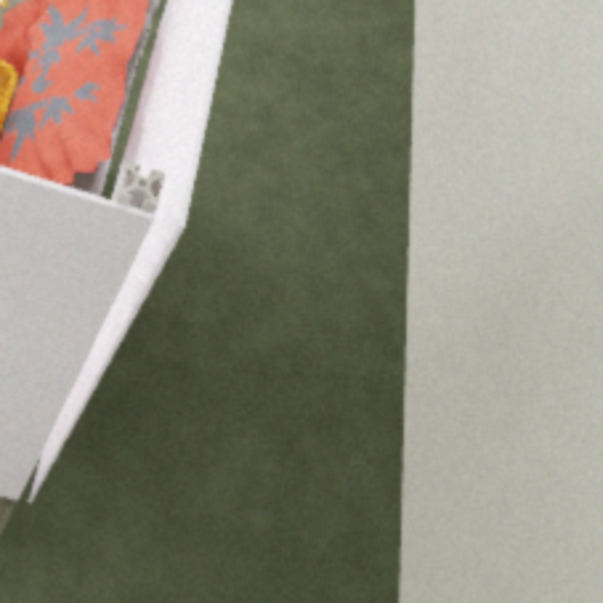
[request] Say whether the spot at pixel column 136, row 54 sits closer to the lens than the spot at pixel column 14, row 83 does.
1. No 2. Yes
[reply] 1
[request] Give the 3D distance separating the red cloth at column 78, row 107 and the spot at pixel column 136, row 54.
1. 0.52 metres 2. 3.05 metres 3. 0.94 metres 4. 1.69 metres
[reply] 1
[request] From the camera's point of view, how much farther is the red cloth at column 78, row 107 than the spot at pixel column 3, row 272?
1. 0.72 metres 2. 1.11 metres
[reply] 1
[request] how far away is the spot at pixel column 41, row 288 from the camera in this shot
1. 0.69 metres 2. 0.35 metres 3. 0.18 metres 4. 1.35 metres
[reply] 1
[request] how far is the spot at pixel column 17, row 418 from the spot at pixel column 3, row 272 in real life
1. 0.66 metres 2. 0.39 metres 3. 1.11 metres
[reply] 2
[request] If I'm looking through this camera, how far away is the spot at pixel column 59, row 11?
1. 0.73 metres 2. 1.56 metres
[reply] 2
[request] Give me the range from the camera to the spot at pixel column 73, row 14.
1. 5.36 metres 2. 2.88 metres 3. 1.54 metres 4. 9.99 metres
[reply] 3
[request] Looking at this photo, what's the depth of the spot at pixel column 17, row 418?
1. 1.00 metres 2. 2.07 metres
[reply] 1
